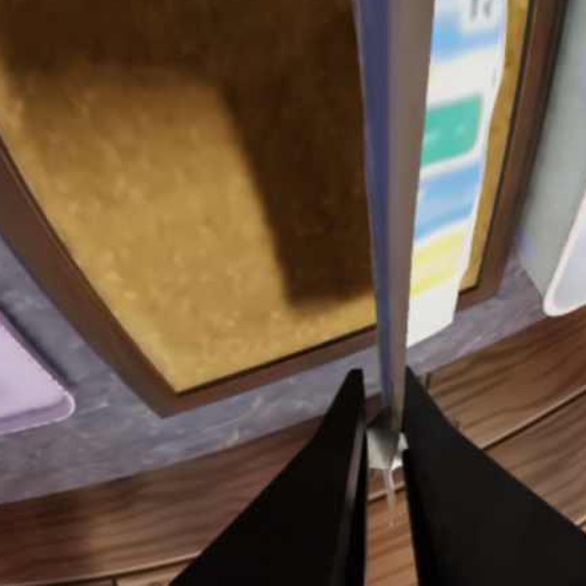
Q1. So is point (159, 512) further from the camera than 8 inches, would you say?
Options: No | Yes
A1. Yes

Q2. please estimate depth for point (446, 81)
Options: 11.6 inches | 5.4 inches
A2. 5.4 inches

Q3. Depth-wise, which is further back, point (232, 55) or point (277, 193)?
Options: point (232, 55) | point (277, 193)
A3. point (277, 193)

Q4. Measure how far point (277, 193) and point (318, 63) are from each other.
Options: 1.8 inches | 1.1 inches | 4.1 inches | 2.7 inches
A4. 2.7 inches

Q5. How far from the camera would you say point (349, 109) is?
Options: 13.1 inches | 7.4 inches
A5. 7.4 inches

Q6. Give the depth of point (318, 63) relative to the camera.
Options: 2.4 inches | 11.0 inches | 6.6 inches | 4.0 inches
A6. 6.6 inches

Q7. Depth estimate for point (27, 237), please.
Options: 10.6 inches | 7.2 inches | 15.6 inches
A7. 7.2 inches

